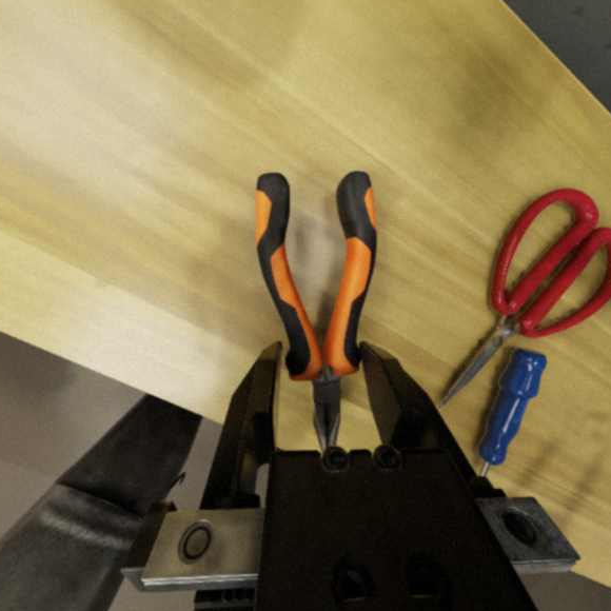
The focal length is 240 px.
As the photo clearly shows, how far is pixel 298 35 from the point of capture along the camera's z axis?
0.127 metres

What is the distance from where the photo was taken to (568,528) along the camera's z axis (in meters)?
0.219

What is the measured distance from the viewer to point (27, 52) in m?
0.117

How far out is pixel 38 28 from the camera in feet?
0.381

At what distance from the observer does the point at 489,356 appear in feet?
0.546

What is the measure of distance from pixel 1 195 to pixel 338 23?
19.6 cm

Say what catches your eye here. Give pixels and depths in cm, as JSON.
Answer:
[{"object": "blue screwdriver", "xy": [514, 381], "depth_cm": 16.3}, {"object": "red handled scissors", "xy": [539, 272], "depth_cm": 15.6}]

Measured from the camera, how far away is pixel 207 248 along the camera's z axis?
0.141 meters

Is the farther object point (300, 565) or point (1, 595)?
point (1, 595)

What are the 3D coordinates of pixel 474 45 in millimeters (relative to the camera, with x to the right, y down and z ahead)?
(93, -144, 137)

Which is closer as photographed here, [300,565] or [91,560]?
[300,565]

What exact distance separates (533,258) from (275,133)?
0.608 ft

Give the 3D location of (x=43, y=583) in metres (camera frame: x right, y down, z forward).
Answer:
(-0.162, 0.171, 0.143)

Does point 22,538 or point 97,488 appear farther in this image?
point 97,488

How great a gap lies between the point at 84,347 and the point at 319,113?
0.192m

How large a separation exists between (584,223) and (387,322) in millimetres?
137

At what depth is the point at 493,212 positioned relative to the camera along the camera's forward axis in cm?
15.6

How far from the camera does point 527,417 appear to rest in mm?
190
